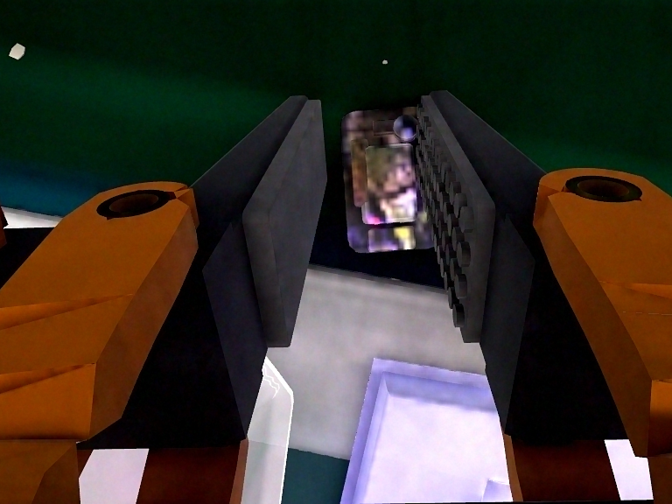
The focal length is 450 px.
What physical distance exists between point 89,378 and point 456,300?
0.158 ft

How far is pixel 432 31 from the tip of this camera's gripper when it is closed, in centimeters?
4.3

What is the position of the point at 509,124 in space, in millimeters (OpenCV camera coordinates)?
(49, -36, 121)

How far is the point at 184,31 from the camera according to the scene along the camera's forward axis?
0.131m

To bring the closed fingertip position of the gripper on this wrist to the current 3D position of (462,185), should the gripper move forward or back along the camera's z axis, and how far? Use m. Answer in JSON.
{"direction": "back", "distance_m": 0.050}

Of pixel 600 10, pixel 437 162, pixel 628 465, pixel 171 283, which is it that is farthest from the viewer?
pixel 600 10

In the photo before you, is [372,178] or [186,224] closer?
[186,224]

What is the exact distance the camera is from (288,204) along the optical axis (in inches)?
2.44

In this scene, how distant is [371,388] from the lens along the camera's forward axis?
0.379 feet

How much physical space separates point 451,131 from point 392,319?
58 mm

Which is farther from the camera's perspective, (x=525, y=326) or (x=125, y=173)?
(x=125, y=173)

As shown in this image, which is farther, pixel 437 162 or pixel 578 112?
pixel 578 112

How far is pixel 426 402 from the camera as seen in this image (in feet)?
0.335

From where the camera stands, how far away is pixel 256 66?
129 millimetres

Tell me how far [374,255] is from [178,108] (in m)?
0.070

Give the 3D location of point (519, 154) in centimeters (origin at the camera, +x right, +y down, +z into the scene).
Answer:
(2.5, -1.3, 6.0)

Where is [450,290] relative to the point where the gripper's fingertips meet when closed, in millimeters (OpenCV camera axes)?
(8, 32, -44)

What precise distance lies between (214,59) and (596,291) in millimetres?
129

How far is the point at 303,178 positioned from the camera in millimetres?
75

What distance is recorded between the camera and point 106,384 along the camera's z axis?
0.024 metres

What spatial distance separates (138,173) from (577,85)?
4.97 inches

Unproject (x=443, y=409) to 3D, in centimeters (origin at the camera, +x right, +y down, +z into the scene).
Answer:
(2.5, 3.6, 10.1)

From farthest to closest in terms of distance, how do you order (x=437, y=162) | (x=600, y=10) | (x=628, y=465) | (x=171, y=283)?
(x=600, y=10), (x=628, y=465), (x=437, y=162), (x=171, y=283)

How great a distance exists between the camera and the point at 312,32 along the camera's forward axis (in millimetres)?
127

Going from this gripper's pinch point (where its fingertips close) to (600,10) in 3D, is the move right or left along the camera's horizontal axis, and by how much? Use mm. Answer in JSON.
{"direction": "right", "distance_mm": 65}

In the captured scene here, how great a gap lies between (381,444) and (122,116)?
0.114 metres

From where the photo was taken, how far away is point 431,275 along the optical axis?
0.124 meters
